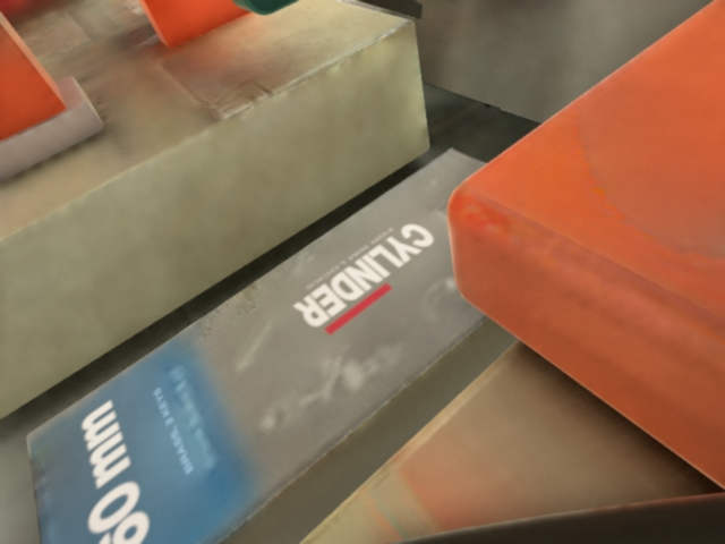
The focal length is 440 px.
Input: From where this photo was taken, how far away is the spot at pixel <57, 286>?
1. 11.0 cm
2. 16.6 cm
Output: 1.
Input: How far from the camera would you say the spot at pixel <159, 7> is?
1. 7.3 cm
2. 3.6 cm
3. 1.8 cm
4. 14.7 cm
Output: 4.
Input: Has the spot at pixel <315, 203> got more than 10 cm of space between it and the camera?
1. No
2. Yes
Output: 2.
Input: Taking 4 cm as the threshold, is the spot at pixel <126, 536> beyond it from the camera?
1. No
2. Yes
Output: 2.
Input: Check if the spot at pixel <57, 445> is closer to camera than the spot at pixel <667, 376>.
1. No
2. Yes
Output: 1.
